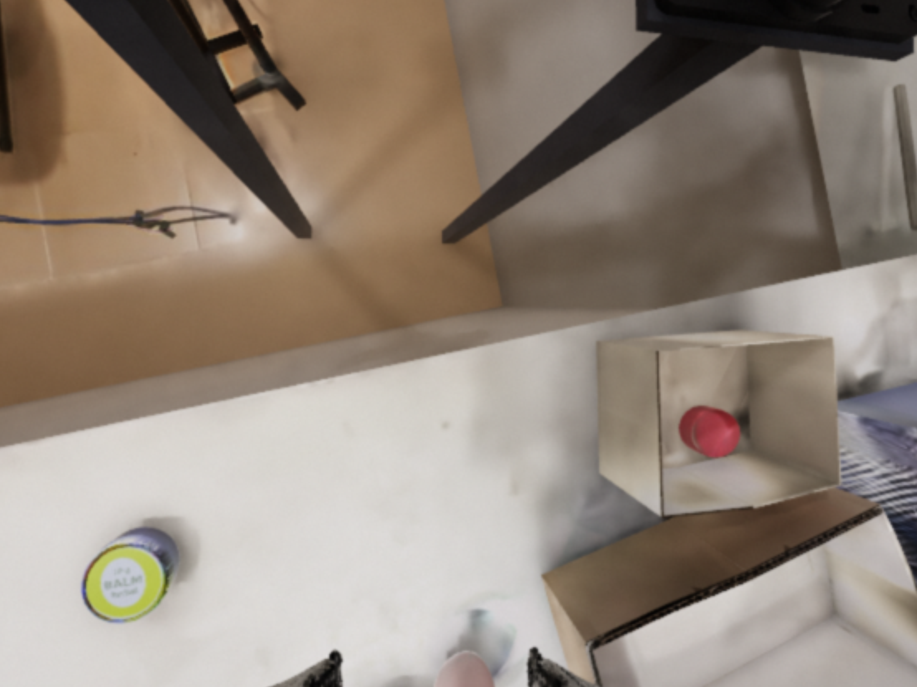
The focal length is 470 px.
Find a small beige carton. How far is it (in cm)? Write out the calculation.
Location: (649, 379)
Endpoints: (711, 333), (724, 511)
Size in pixels = sqrt((724 - 711)**2 + (511 - 333)**2) = 178 px
Physical size ~ 9.5 cm
Distance = focal length * physical size / size in pixels = 470 * 9.5 / 178 = 25.1 cm
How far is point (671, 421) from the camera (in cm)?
29.7
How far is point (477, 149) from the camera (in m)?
1.53
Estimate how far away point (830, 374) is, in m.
0.25
